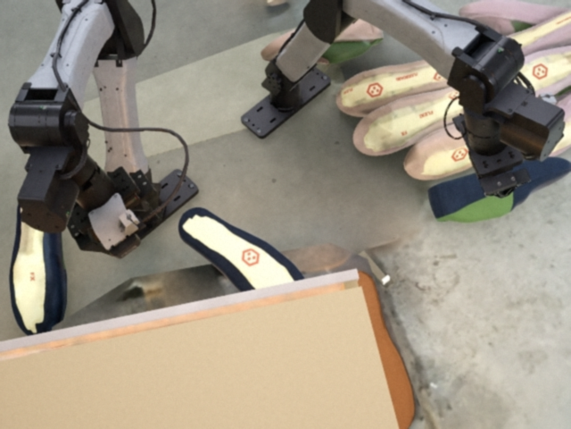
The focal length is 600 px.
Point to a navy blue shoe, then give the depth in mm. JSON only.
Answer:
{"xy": [255, 256], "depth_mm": 944}

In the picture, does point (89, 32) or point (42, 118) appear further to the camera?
point (89, 32)

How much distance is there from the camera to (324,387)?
0.47m

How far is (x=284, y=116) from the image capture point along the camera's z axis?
122.1 cm

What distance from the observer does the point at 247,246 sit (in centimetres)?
95.2

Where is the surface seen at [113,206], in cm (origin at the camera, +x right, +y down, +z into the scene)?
(-24.1, -1.2, 84.9)

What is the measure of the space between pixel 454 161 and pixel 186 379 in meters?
0.76

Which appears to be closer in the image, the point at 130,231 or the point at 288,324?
the point at 288,324

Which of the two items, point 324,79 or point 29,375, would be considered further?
point 324,79

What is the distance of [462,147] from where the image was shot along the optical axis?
1082 mm

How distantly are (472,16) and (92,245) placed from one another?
0.88m

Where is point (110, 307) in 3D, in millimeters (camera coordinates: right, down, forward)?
(-295, 155, 1015)

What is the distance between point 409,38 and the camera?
78.7 cm

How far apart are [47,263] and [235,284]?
0.36 meters

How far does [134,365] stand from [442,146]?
74.8 cm

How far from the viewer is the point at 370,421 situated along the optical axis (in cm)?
45.6

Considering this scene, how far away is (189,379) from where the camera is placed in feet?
1.57

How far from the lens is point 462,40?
0.75m
